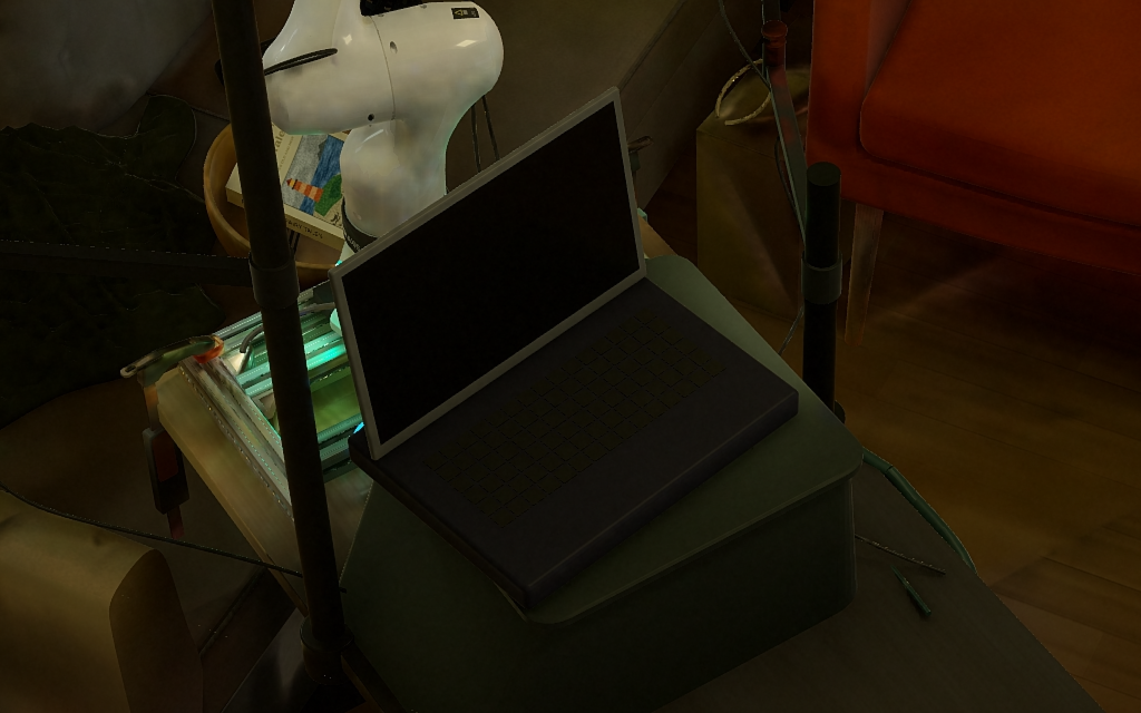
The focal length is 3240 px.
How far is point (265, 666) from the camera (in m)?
3.89
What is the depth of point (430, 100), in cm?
332.6
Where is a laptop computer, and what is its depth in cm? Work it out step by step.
Location: (551, 293)
Opposite edges: (436, 200), (646, 524)
Span in the image = √((646 − 436)² + (524 − 200)²) = 386 px
Actual span ≈ 37.0 cm
Distance from the camera = focal length × actual span / span in the image = 3240 × 37.0 / 386 = 310.6 cm
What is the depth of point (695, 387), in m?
3.21
